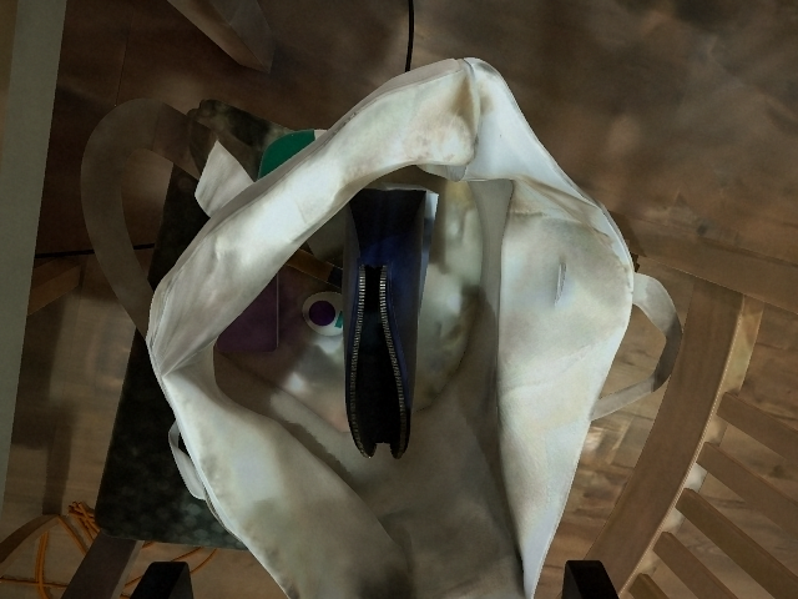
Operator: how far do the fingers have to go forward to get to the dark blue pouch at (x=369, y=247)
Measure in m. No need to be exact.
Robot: ~0.21 m.
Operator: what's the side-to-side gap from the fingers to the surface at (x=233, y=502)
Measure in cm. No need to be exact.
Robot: 6 cm left.
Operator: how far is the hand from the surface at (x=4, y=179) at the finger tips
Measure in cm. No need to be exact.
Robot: ~20 cm.
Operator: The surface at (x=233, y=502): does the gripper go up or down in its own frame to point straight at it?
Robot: Down.
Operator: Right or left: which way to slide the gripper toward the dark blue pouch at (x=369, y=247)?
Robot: Left.
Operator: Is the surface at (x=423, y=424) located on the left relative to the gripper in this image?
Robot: Nope.
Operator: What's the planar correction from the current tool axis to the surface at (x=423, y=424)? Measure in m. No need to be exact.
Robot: 0.03 m right; 0.15 m down.
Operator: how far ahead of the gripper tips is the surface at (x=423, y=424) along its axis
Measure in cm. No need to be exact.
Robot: ~34 cm.
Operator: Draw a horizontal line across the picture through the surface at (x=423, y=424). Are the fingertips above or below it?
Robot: Below.
